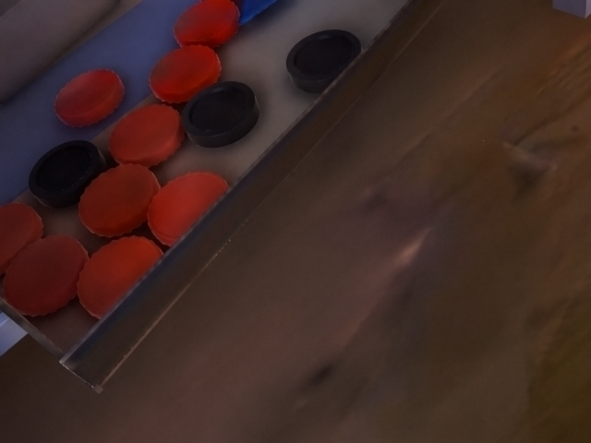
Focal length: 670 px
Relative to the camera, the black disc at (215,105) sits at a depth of 27.5 centimeters.
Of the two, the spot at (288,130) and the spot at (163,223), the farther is the spot at (163,223).
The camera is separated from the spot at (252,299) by 45.1 centimeters.
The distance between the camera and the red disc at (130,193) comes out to 25.7 centimeters.
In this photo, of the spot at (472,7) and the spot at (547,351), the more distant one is the spot at (472,7).
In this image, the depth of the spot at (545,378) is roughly 36.6 centimeters.
